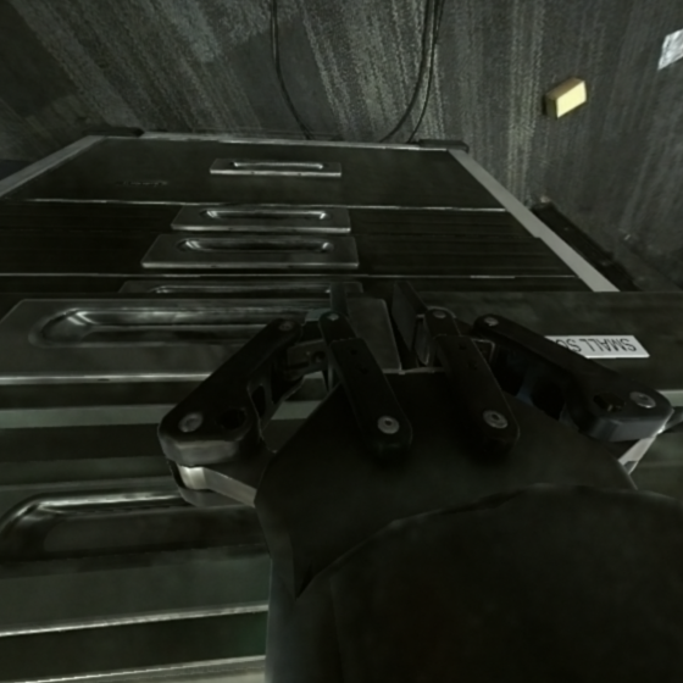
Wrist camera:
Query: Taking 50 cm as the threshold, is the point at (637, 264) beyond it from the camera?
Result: Yes.
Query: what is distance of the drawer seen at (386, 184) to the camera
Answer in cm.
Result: About 41.7 cm.
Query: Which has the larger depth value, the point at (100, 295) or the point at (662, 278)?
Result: The point at (662, 278).
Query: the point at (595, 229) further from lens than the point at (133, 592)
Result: Yes.
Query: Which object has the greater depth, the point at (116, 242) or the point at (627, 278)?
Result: The point at (627, 278).
